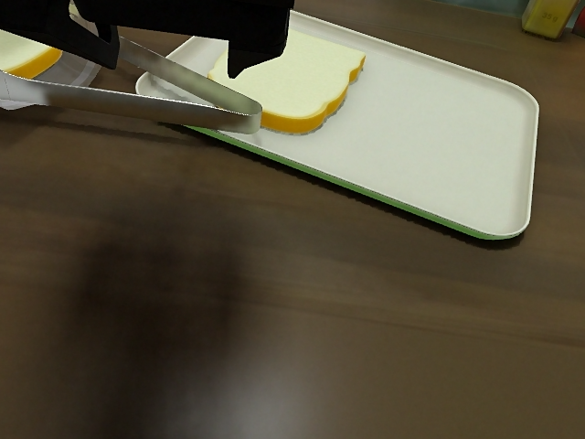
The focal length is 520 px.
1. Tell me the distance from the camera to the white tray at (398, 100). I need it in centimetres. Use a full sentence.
The white tray at (398, 100) appears at a camera distance of 45.5 centimetres.
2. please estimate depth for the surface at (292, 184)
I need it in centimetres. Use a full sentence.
Looking through the camera, the surface at (292, 184) is about 36.0 centimetres away.
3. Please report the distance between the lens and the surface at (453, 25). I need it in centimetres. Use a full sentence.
Seen from the camera, the surface at (453, 25) lies at a depth of 59.4 centimetres.
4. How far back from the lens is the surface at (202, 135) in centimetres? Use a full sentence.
Seen from the camera, the surface at (202, 135) lies at a depth of 38.2 centimetres.
